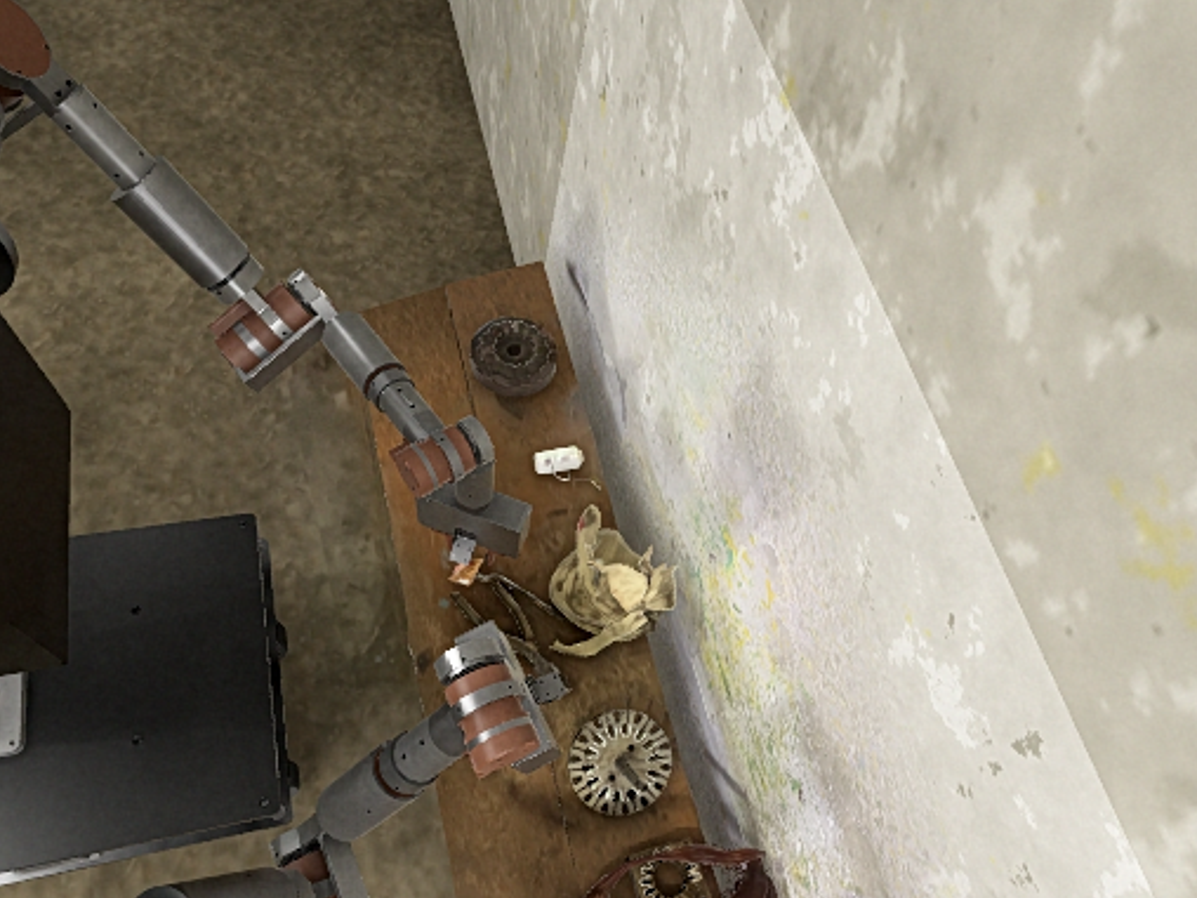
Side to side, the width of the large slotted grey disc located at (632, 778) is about 0.14 meters.
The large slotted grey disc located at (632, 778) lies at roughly 1.03 meters from the camera.
